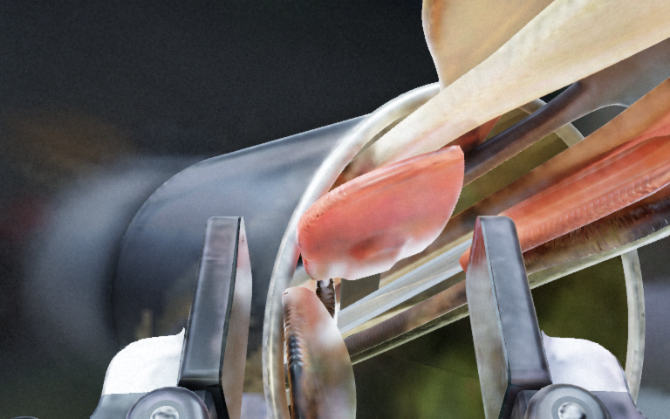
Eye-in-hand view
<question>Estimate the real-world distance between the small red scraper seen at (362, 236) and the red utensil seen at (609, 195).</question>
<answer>Close to 53 millimeters.</answer>
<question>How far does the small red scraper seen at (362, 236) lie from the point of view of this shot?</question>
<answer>Its depth is about 154 millimeters.</answer>
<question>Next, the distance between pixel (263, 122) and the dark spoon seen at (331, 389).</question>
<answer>That's roughly 226 millimeters.</answer>
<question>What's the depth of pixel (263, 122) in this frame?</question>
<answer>348 millimeters.</answer>
